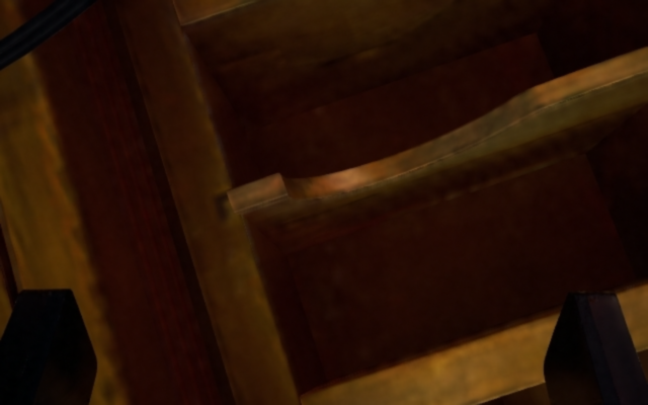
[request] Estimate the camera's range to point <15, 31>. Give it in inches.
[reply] Close to 7.0 in.
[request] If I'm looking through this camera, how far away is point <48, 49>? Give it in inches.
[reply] The depth is 8.2 in.
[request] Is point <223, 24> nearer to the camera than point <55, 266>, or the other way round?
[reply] Point <55, 266> is nearer.
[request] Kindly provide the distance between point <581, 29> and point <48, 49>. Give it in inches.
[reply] ~9.0 in
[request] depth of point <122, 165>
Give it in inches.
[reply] Approximately 12.0 in.
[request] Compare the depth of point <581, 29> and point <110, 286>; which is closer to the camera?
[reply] Point <110, 286> is in front.
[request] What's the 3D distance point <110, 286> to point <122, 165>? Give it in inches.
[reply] Roughly 4.8 in in a straight line.
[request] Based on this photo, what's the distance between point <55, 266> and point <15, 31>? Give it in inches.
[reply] Close to 2.2 in.
